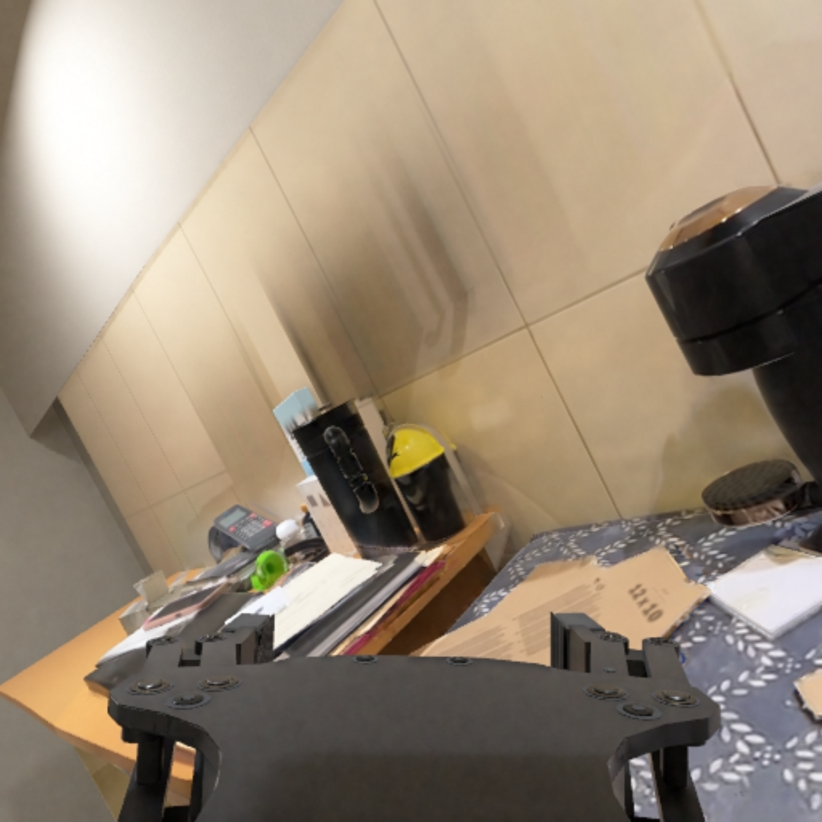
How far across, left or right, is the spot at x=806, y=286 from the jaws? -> right 0.278 meters
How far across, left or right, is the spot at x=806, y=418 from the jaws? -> right 0.305 meters
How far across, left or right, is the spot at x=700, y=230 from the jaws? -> right 0.222 meters
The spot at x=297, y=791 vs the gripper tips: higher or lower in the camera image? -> lower
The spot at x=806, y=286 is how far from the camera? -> 0.438 meters
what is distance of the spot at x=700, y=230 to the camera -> 0.477 meters
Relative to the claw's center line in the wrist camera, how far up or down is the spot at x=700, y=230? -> up 0.226 meters
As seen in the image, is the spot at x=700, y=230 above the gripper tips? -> yes
